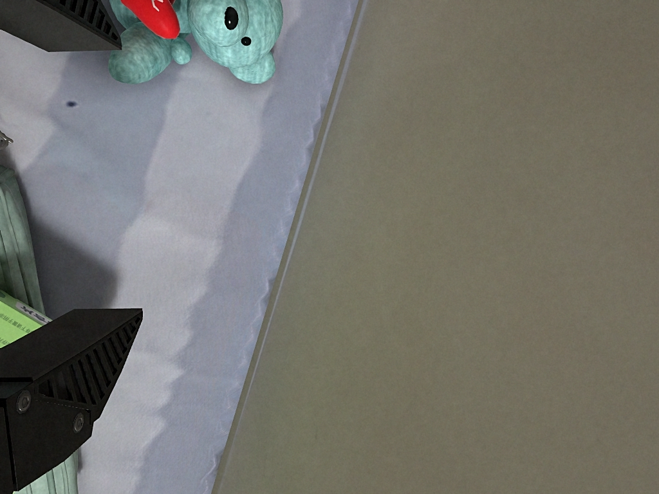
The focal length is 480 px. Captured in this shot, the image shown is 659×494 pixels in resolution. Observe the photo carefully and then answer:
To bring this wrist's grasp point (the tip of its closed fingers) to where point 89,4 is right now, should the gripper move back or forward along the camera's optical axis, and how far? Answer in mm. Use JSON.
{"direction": "back", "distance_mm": 47}

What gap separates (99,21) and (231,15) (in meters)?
0.098

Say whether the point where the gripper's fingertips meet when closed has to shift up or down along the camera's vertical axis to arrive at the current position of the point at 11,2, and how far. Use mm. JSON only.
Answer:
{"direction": "up", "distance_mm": 38}

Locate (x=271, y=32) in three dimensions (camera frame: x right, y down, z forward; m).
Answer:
(-0.034, -0.126, 0.280)

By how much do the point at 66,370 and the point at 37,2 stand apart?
0.330 ft

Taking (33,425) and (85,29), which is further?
(85,29)

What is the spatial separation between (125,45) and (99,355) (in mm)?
172

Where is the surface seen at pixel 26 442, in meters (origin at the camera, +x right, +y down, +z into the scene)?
(-0.075, 0.049, 0.119)

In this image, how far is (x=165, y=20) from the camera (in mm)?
239

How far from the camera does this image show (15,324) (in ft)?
0.751

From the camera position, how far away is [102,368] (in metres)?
0.157

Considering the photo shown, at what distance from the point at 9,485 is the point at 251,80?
0.257 m

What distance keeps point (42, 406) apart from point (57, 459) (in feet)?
0.058

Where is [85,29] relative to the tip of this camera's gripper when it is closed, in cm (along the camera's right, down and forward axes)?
(1.0, -4.2, -4.8)

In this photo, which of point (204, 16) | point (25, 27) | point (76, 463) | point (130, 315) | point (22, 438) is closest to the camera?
point (22, 438)

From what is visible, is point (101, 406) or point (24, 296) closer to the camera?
point (101, 406)

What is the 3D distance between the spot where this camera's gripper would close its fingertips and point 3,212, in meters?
0.095

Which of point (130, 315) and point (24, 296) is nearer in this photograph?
point (130, 315)

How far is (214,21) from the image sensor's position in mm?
243

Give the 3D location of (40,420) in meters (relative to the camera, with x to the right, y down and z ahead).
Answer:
(-0.075, 0.045, 0.124)

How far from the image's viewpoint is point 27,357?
13.6 cm

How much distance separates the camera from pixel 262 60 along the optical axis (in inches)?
11.77

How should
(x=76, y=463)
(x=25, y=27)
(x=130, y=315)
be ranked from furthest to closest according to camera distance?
1. (x=76, y=463)
2. (x=130, y=315)
3. (x=25, y=27)

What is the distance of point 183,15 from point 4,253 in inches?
6.28

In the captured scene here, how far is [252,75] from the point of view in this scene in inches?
12.00

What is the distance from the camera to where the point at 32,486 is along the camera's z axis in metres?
0.260

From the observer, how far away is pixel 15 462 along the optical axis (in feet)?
0.376
